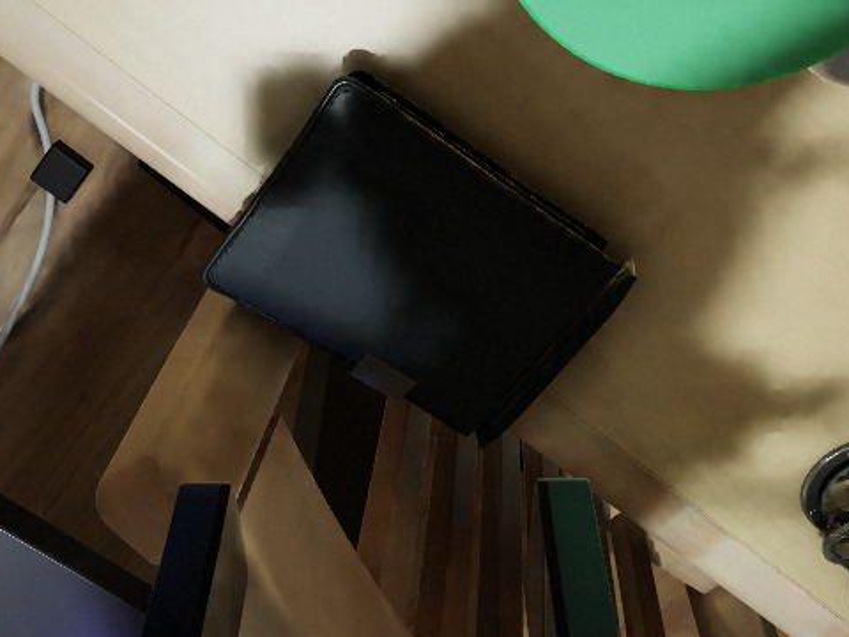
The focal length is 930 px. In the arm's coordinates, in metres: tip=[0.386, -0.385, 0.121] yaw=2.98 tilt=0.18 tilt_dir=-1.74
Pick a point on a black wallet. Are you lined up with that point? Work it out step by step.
Black wallet: pixel (388, 289)
Going straight down, the gripper lands at: (393, 174)
Error right in the image ≈ -0.002 m
Error up in the image ≈ -0.038 m
Image right, in the arm's axes = (cos(yaw), sin(yaw)) = (cos(2.98), sin(2.98)) = (-0.987, 0.161)
Image up, in the arm's axes = (-sin(yaw), cos(yaw)) = (-0.161, -0.987)
Move = error right × image right + error up × image up = -0.002 × (-0.987, 0.161) + (-0.038) × (-0.161, -0.987) = (0.008, 0.037) m
New position = tip + move = (0.386, -0.385) + (0.008, 0.037) = (0.394, -0.348) m
Length of the move = √(0.008² + 0.037²) = 0.038 m
Lined up (within 0.02 m)? 0.038 ≥ 0.02, so no
